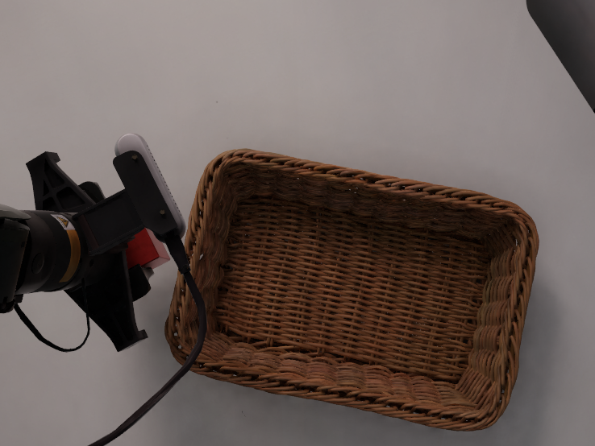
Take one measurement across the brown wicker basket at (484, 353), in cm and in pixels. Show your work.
Physical size ≈ 20.0 cm
Edges: (332, 403), (376, 173)
Size in the image = sqrt((376 - 332)^2 + (403 - 173)^2) = 234 px
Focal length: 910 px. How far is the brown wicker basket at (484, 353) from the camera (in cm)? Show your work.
Distance from the camera = focal length * physical size / size in the image = 910 * 20.0 / 234 = 77.8 cm
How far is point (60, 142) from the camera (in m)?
0.874
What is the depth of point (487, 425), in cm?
76.1
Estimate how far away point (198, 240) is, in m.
0.786
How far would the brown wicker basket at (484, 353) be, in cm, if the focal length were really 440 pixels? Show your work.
Distance from the camera = focal length * physical size / size in the image = 440 * 20.0 / 234 = 37.6 cm
